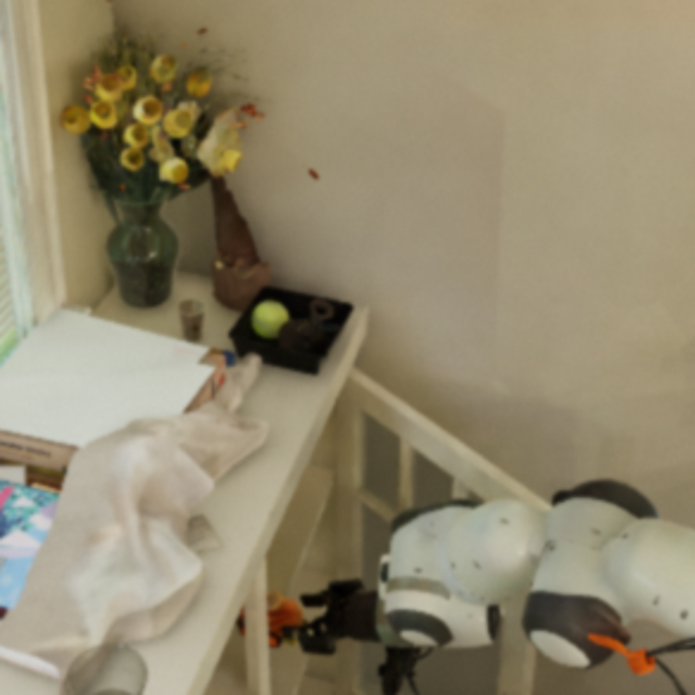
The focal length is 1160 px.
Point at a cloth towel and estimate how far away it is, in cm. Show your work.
Position in the image: (143, 481)
Opposite edges: (62, 491), (192, 550)
Size in the image = √((192 - 62)² + (550 - 491)²) = 143 px
Actual size ≈ 19.4 cm
Depth = focal length · actual size / size in the image = 1160 · 19.4 / 143 = 157.4 cm
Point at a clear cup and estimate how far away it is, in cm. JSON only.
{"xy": [103, 693], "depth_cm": 132.7}
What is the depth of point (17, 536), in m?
1.520
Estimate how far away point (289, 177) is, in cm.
205.2
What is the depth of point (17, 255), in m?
1.806
